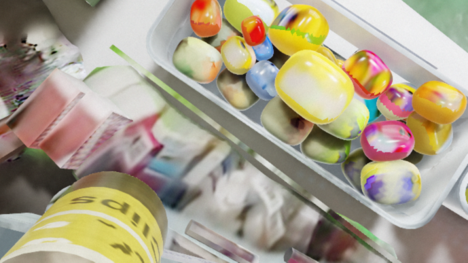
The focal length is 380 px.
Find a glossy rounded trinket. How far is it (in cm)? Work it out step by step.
Location: (430, 102)
Edge pixels: (429, 120), (447, 84)
Size in the image = sqrt((447 - 429)**2 + (120 - 84)**2) = 40 px
True size ~ 2.9 cm
Distance from the camera = focal length * true size / size in the image = 380 * 2.9 / 40 = 27.6 cm
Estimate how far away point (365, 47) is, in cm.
31.3
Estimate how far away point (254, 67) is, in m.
0.320
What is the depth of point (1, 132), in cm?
28.4
